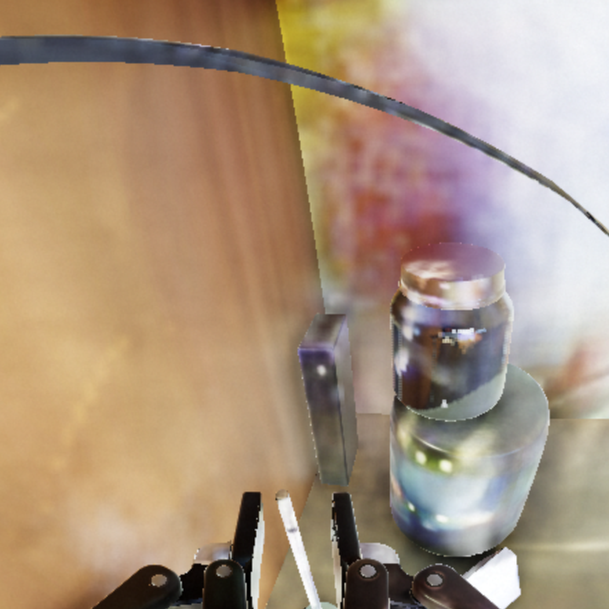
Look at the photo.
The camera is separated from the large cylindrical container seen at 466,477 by 18.8 centimeters.
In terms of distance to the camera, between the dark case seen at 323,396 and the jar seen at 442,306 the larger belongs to the dark case.
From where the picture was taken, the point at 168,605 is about 9.1 centimeters away.
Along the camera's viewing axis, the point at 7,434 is 7.8 centimeters out.
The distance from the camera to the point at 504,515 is 20.5 centimeters.
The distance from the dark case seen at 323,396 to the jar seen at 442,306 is 10.8 centimeters.
